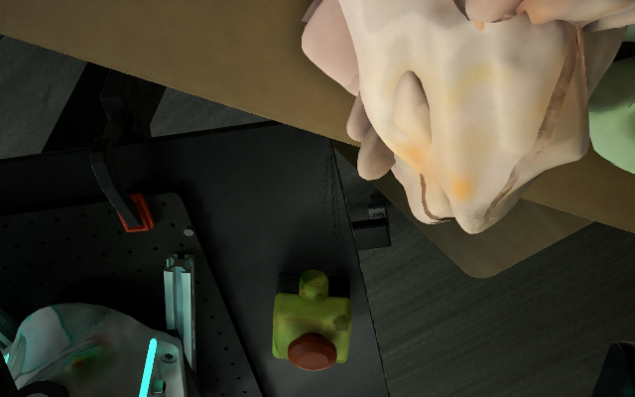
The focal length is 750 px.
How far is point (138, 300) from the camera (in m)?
0.75
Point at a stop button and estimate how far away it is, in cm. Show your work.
Location: (305, 322)
Endpoints: (310, 370), (314, 270)
Span in the image = √((314 − 310)² + (370 − 270)²) = 100 px
Actual span ≈ 9.2 cm
Distance = focal length × actual span / span in the image = 750 × 9.2 / 100 = 69.0 cm
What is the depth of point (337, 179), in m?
0.66
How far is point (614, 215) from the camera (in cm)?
47.1
